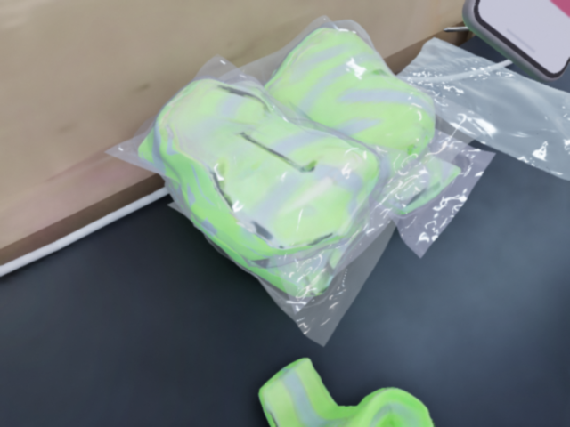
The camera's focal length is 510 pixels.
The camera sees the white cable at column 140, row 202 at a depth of 0.374 meters.
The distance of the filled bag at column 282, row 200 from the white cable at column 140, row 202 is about 0.144 meters.
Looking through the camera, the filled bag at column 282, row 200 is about 0.275 meters away.
